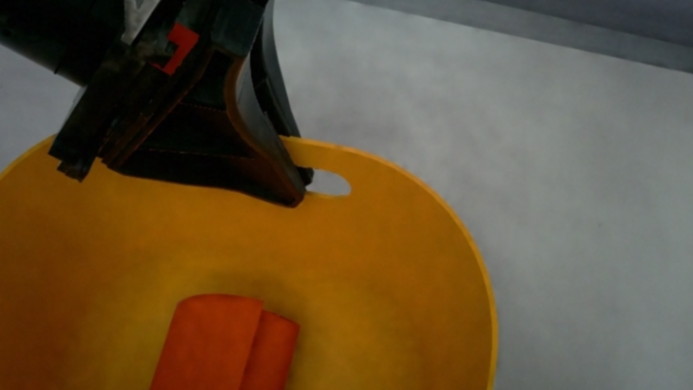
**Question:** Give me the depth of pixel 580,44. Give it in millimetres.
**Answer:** 623 mm.

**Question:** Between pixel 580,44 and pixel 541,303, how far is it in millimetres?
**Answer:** 222 mm.

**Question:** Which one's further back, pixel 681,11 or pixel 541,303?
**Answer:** Pixel 681,11.

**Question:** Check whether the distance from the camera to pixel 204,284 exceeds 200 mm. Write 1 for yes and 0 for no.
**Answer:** 1

